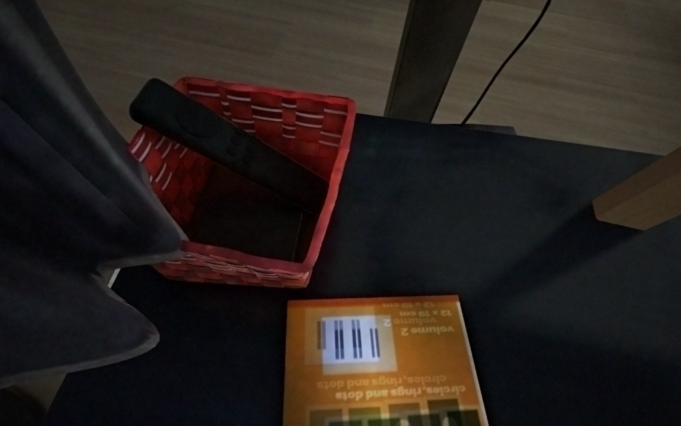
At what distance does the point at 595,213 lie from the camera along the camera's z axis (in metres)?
0.290

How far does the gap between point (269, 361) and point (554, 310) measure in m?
0.223

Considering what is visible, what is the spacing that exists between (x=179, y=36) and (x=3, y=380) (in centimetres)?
123.3

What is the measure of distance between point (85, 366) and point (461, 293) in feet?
0.767

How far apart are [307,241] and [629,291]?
0.271m

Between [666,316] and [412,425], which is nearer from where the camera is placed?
[412,425]

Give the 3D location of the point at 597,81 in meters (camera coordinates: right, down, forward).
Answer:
(0.895, -0.457, 1.061)

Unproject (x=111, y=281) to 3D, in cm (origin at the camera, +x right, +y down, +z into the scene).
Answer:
(-45.6, 13.7, 60.6)

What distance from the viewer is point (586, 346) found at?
0.229 metres

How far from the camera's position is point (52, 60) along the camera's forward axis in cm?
12.7

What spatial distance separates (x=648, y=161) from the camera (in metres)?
0.329

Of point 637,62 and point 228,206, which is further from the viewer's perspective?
point 637,62

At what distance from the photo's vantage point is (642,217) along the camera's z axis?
0.271 m

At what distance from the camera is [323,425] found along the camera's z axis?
19.0cm

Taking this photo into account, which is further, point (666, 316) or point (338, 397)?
point (666, 316)

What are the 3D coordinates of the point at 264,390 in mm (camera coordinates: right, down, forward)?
(-51, 118, 202)

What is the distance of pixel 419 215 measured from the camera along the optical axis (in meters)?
0.277

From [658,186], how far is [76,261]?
38.0 centimetres

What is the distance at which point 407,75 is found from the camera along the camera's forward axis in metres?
0.591

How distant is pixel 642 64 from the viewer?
3.698 ft

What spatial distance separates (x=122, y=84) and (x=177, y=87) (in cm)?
92.8

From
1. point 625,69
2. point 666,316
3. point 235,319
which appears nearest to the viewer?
point 235,319

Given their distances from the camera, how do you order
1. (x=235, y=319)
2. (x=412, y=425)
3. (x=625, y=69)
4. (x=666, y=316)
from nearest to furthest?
(x=412, y=425), (x=235, y=319), (x=666, y=316), (x=625, y=69)
